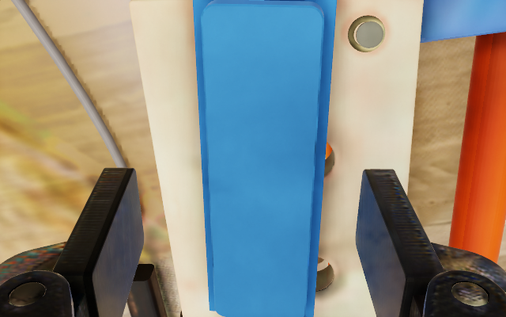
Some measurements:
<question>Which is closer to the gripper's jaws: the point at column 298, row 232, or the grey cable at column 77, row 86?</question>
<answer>The point at column 298, row 232</answer>
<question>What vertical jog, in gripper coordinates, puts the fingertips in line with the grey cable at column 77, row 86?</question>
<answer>Down 2.8 centimeters</answer>
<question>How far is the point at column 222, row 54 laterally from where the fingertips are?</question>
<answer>Left 0.6 centimeters</answer>
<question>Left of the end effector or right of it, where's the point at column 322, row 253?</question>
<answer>Right</answer>
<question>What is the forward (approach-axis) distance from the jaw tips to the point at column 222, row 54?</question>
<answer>0.8 centimeters</answer>
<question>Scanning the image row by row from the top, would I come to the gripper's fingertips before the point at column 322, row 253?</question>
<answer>Yes</answer>
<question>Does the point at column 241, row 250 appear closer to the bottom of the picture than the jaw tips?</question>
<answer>Yes</answer>
